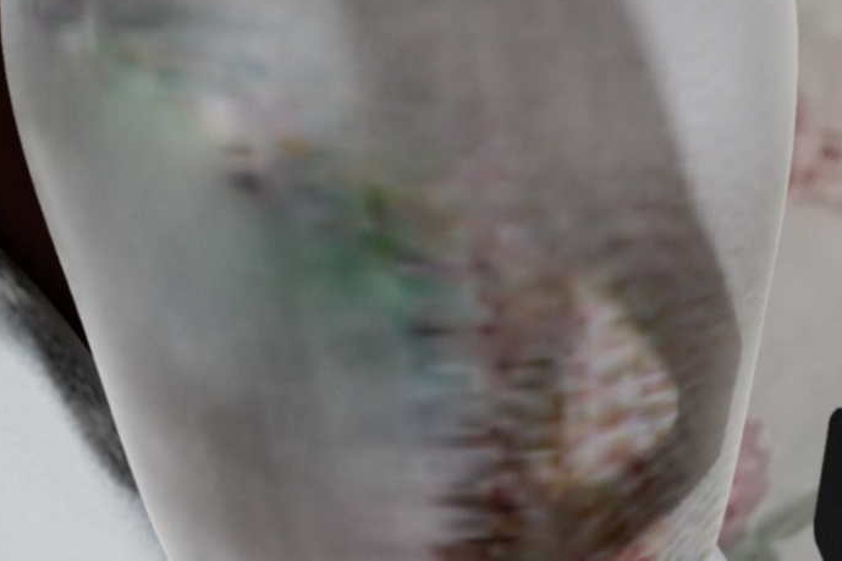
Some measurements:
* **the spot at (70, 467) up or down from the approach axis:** down
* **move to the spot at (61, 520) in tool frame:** left: 5 cm, down: 4 cm and forward: 5 cm
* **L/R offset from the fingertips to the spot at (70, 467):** left: 5 cm
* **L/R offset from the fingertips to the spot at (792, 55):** right: 4 cm
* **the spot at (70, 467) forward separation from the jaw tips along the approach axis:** 5 cm
